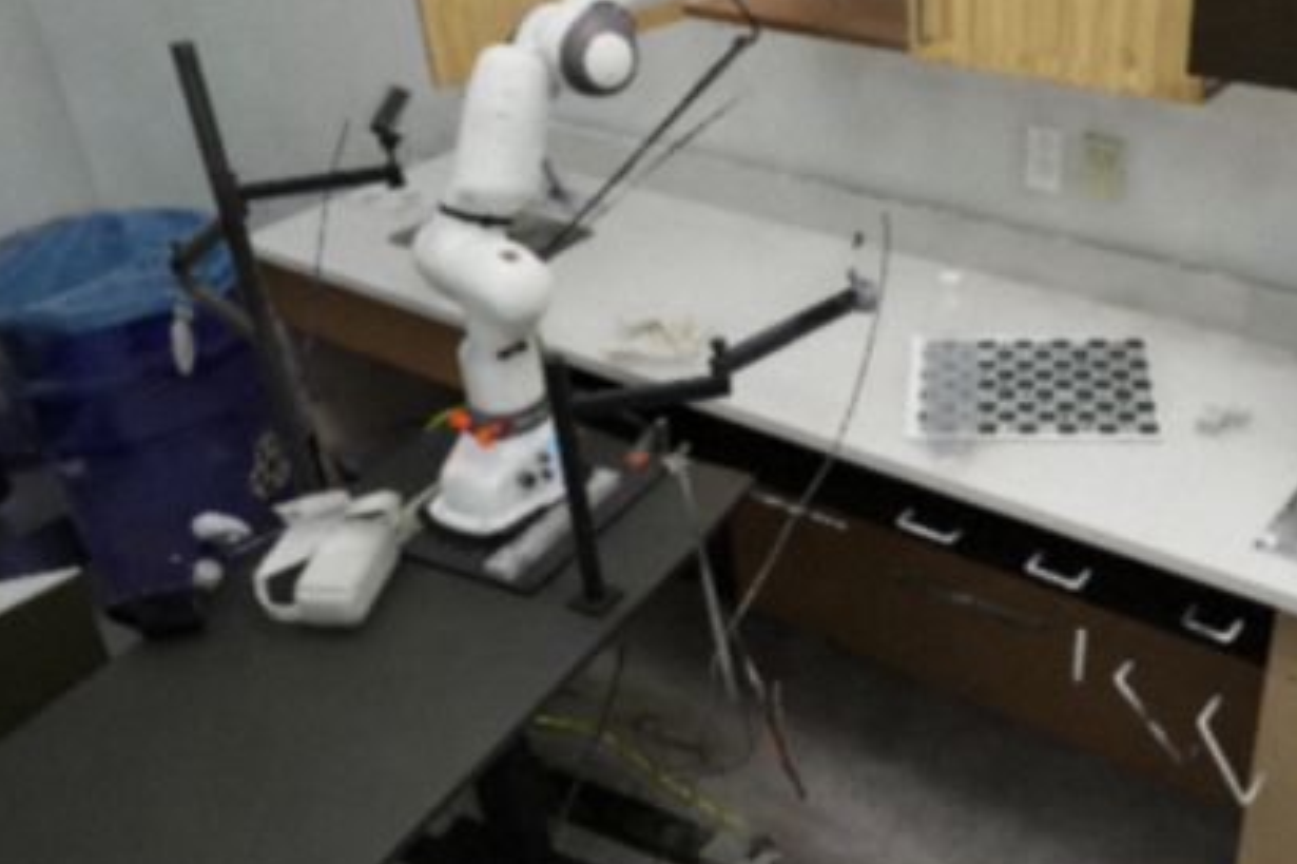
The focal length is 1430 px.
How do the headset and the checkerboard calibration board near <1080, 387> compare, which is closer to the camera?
The headset.
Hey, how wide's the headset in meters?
0.17 m.
